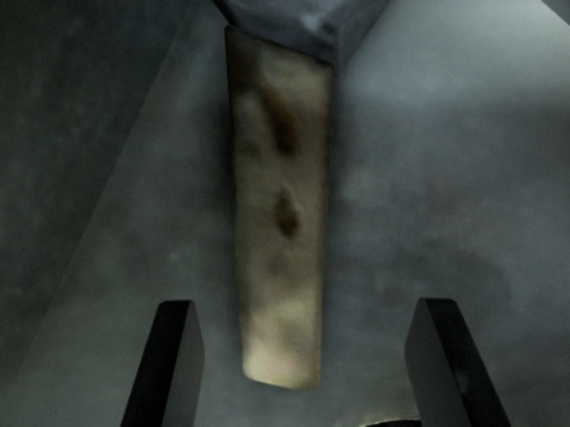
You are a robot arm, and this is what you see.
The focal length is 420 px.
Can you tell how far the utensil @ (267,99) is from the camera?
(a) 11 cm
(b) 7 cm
a
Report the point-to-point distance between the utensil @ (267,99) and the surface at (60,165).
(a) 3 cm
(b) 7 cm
b
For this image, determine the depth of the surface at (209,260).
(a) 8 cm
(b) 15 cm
b
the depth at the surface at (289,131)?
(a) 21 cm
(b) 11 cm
b
